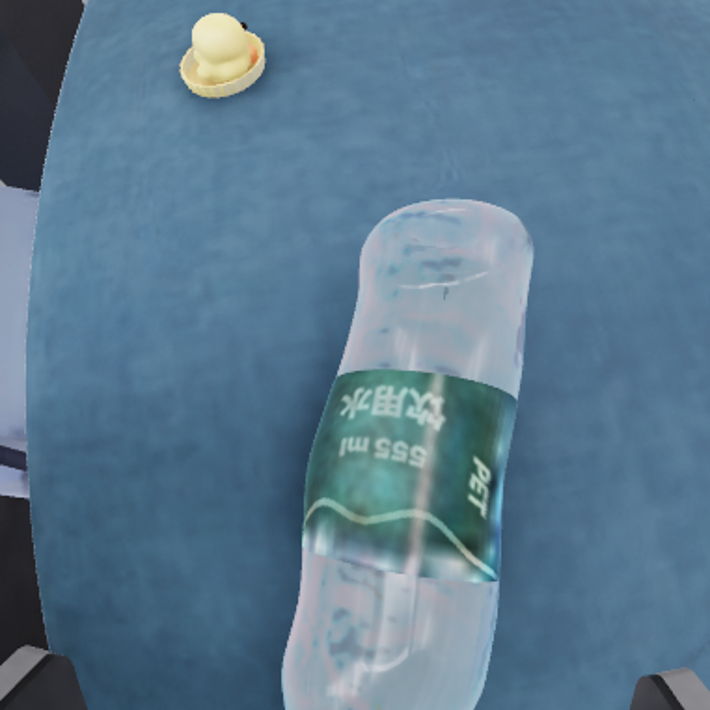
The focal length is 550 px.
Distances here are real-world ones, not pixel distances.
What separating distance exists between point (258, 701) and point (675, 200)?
0.956 ft

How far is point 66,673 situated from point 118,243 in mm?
216

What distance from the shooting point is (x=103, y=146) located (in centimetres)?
26.5

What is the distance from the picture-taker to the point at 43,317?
0.238m

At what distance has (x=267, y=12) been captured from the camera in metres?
0.286

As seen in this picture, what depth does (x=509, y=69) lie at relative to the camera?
0.853 ft

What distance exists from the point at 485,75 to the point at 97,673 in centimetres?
34.0

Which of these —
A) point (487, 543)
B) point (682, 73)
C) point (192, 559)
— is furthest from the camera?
point (682, 73)

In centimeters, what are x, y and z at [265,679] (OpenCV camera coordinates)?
(-3.6, 12.5, 18.7)

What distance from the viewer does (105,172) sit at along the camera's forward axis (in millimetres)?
259

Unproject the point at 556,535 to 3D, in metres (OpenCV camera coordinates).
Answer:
(0.076, 0.070, 0.195)

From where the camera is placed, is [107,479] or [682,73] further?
[682,73]

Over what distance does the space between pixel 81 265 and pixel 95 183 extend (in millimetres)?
48

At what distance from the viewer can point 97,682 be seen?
7.45 inches

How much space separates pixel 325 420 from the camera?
0.168 m

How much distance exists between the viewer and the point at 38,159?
1.726 ft

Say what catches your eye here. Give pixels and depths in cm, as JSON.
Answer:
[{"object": "clear water bottle", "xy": [448, 377], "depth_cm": 15.3}]

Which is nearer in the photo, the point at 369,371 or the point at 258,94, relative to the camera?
the point at 369,371
